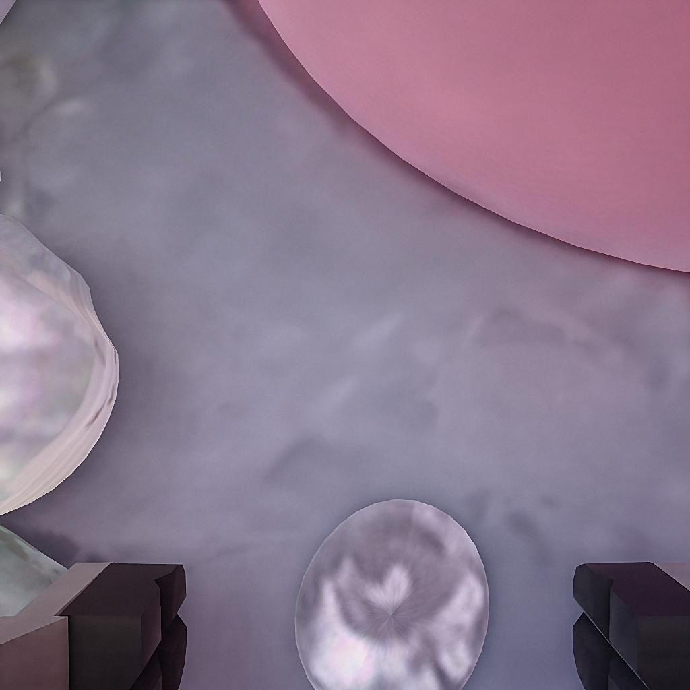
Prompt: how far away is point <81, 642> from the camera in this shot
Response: 6 cm.

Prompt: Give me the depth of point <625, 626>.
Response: 6 cm.

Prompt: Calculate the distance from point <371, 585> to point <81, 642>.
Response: 4 cm.

